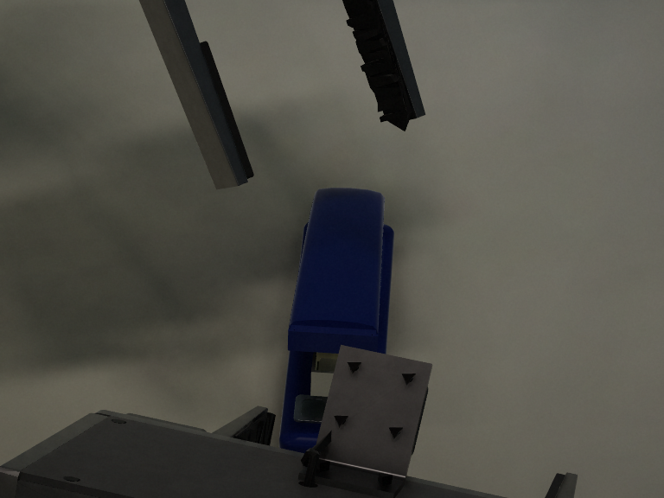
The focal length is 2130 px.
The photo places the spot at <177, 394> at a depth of 78.4 cm.
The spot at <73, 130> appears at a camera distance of 89.8 cm.
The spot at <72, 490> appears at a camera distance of 54.5 cm.
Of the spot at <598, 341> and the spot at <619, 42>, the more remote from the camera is the spot at <619, 42>.
